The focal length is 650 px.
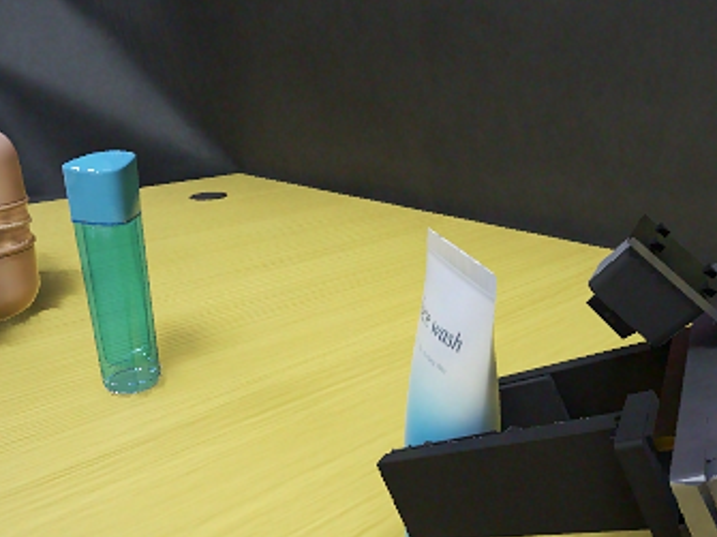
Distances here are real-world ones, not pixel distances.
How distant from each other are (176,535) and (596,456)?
0.567 ft

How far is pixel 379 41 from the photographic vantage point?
711mm

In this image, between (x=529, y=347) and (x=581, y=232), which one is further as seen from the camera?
(x=581, y=232)

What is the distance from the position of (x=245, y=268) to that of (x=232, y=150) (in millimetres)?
561

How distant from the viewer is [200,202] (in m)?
0.90

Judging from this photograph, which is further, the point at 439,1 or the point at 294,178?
the point at 294,178

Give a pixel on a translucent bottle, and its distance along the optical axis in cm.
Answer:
(116, 311), 35.2 cm

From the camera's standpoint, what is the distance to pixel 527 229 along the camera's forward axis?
73.1 centimetres

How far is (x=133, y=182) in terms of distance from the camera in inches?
13.74

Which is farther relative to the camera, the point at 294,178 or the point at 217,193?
the point at 294,178

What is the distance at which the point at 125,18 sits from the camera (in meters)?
1.05

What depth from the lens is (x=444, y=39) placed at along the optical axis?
65.2cm

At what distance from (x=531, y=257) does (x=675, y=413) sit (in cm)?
48.7

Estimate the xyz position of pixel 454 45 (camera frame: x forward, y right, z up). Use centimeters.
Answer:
(64.8, 9.3, 21.8)

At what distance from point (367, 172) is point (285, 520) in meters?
0.66

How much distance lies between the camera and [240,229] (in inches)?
29.41

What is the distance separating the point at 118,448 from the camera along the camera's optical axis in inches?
12.50

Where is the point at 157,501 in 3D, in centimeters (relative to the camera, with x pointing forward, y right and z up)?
(27.8, -8.9, -10.4)
